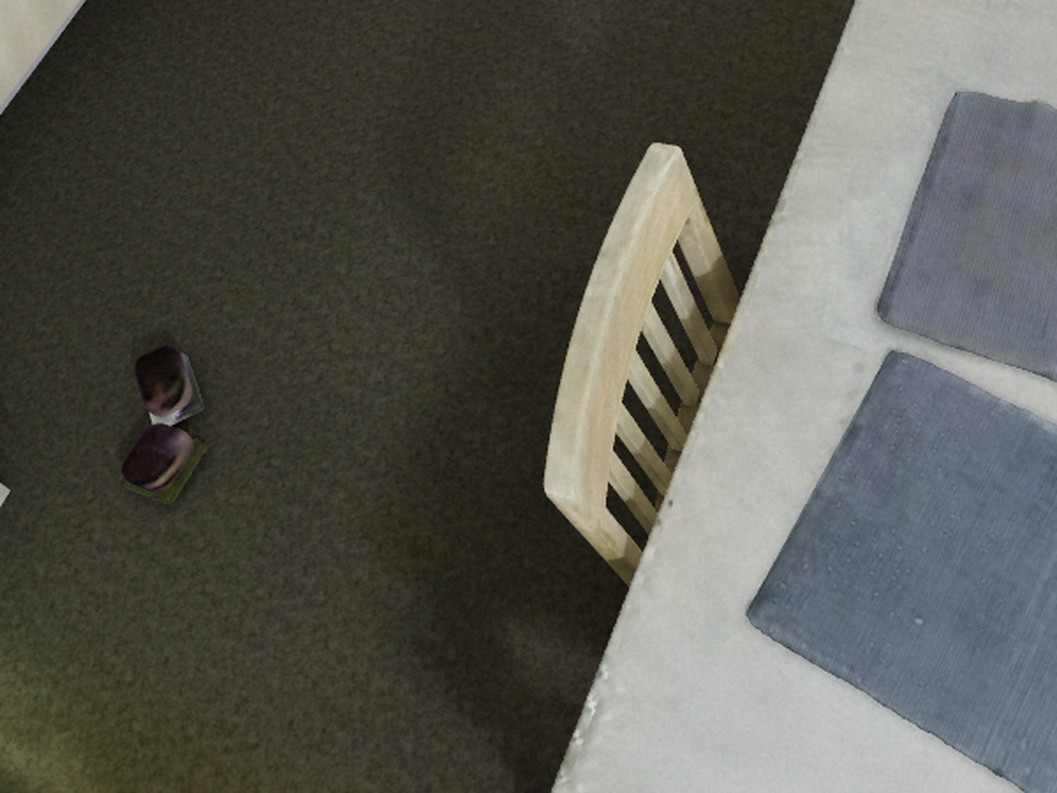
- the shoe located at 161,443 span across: 0.4 feet.
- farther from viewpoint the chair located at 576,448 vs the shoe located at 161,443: The shoe.
